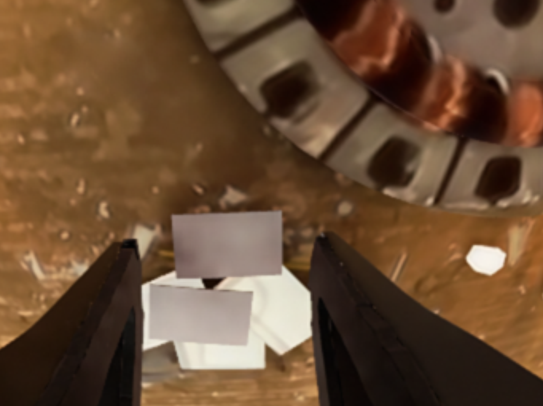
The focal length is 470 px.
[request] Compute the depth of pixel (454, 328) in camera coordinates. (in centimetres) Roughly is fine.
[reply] 6
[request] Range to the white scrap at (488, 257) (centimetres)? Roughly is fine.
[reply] 12
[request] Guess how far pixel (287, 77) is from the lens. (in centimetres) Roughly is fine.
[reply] 8
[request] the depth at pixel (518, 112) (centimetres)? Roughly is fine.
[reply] 8
